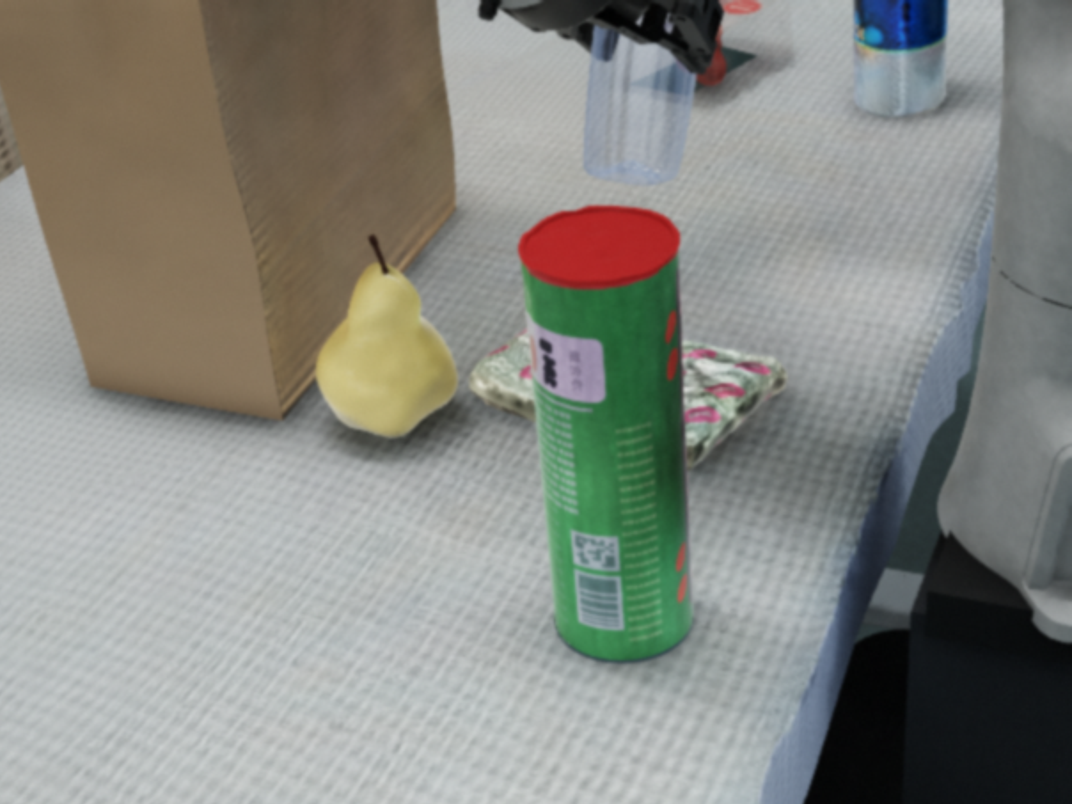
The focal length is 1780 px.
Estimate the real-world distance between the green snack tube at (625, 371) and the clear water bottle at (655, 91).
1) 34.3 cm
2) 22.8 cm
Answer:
1) 34.3 cm
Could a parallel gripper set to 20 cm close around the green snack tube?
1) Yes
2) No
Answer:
1) Yes
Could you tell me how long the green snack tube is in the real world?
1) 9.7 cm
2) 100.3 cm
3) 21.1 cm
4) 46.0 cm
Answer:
3) 21.1 cm
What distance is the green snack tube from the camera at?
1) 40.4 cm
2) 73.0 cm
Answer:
2) 73.0 cm
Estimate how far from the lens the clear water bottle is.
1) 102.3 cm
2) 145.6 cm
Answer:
1) 102.3 cm
